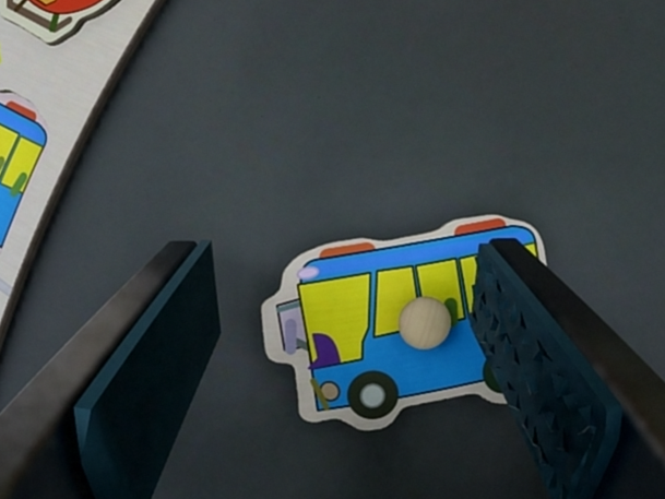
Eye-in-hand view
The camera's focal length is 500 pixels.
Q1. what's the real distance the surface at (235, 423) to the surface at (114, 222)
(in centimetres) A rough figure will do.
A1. 7

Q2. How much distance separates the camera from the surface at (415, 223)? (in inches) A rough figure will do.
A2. 5

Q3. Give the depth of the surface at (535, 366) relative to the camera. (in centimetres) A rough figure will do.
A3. 6

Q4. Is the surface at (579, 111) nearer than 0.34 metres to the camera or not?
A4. yes

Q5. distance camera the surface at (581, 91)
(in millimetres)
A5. 138

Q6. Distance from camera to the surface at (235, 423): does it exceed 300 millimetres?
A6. no

